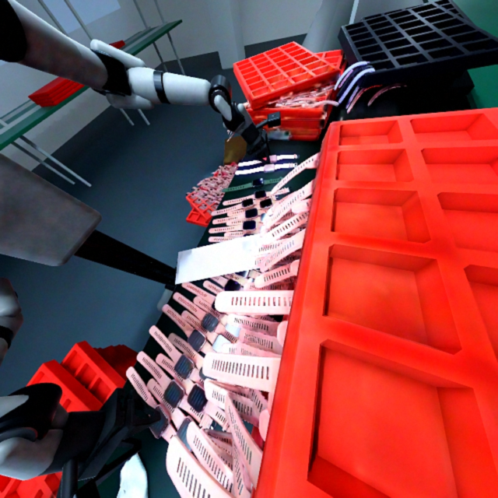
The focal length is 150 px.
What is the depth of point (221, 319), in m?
0.382
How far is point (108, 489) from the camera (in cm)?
29.1
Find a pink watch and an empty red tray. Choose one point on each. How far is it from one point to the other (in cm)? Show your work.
Pink watch: at (199, 394), depth ≈ 31.9 cm
Empty red tray: at (256, 72), depth ≈ 68.0 cm
Offset in the image plane ≈ 112.2 cm
Depth offset = 68.0 - 31.9 = 36.1 cm
Distance = √(offset in the image plane² + depth offset²) = √(112.2² + 36.1²) = 117.9 cm
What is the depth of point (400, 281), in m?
0.111
